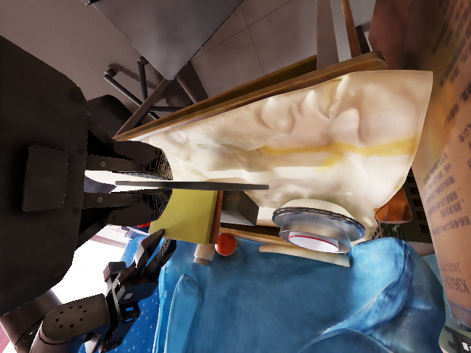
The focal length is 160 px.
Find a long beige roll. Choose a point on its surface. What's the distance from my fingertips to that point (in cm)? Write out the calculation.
Where the fingertips would meet: at (168, 184), depth ~ 19.5 cm
Long beige roll: at (289, 249), depth ~ 41.6 cm
Ahead = object depth - fingertip depth = 41.6 - 19.5 = 22.1 cm
Right of the fingertips ~ 22.2 cm
Down from the fingertips ~ 18.1 cm
Distance = sqrt(ahead**2 + right**2 + down**2) = sqrt(22.1**2 + 22.2**2 + 18.1**2) = 36.2 cm
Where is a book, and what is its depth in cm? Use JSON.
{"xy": [228, 184], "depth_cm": 15.8}
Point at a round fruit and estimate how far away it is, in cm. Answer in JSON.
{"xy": [230, 241], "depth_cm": 50.2}
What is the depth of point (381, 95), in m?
0.112
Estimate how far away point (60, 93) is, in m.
0.058
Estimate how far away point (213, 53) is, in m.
0.816
